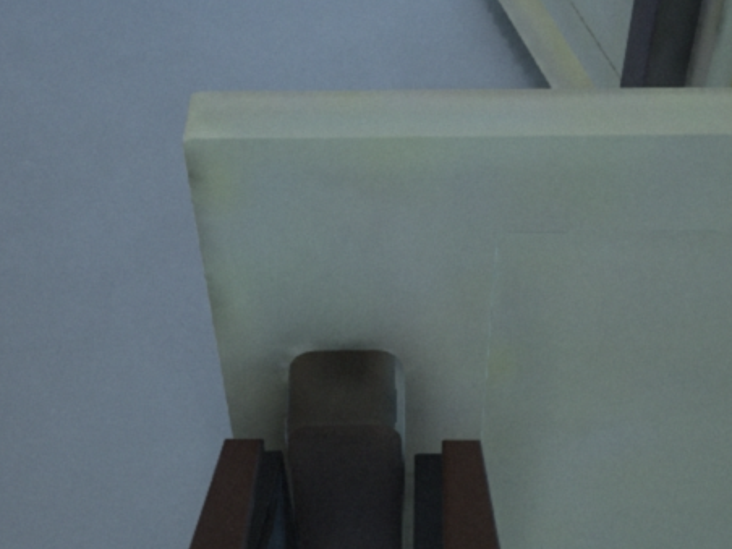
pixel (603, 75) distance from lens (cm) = 31.5
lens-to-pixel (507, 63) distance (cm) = 38.2
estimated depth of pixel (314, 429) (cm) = 12.4
